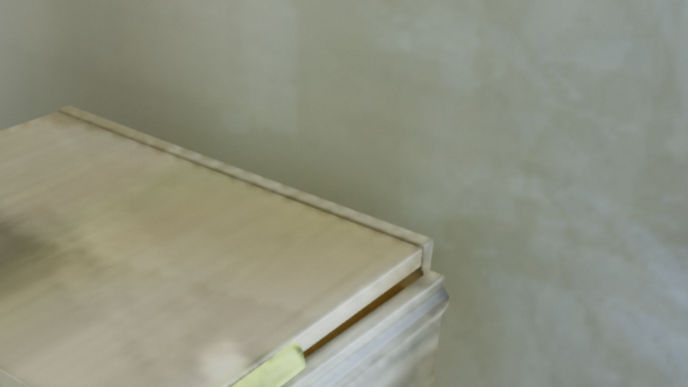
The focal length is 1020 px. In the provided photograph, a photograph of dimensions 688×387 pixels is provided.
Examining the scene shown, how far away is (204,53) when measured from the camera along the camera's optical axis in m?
1.213

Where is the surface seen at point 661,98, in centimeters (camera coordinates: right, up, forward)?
(28.4, 8.5, 90.9)

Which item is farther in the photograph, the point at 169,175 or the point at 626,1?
the point at 169,175

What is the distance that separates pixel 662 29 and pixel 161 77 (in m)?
0.634

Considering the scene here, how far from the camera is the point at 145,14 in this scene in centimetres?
124.8

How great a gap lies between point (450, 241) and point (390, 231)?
135 mm

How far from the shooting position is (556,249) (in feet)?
3.358

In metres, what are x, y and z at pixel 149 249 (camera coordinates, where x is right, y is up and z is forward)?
(-0.180, -0.051, 0.937)

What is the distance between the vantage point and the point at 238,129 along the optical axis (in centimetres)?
122.2

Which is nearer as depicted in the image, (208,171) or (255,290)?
(255,290)

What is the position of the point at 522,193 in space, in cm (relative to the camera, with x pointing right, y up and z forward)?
(18.0, 0.0, 102.5)

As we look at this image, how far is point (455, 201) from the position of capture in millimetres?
1075

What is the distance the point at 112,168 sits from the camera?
1.091 meters

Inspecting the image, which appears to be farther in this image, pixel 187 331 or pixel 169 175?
pixel 169 175

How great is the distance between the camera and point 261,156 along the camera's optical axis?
1.215 m

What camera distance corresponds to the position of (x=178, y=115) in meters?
1.275

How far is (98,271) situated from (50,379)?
159mm

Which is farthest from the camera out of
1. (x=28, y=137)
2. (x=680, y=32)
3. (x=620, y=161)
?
(x=28, y=137)

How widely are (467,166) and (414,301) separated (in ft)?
0.609

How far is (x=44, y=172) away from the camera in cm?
107.3

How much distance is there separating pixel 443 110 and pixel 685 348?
33.3cm

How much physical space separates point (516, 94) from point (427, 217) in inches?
7.21

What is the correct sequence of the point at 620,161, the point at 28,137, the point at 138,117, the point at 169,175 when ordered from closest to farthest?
the point at 620,161
the point at 169,175
the point at 28,137
the point at 138,117
